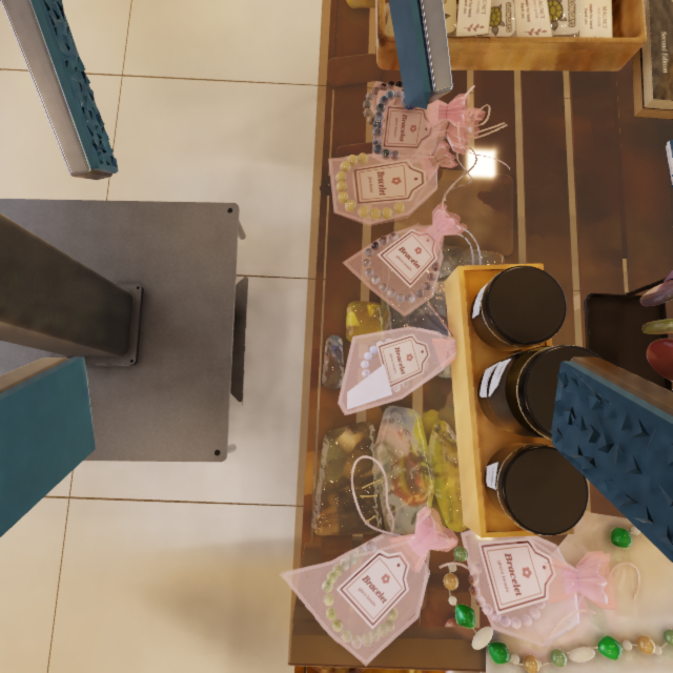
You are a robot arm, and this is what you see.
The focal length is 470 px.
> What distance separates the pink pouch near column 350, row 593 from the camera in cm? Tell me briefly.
That's 41.2 centimeters.
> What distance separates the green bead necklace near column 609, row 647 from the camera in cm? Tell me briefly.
That's 40.9 centimeters.
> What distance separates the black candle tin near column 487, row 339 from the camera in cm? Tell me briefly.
That's 40.5 centimeters.
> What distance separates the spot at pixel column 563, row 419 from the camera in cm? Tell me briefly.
That's 9.4 centimeters.
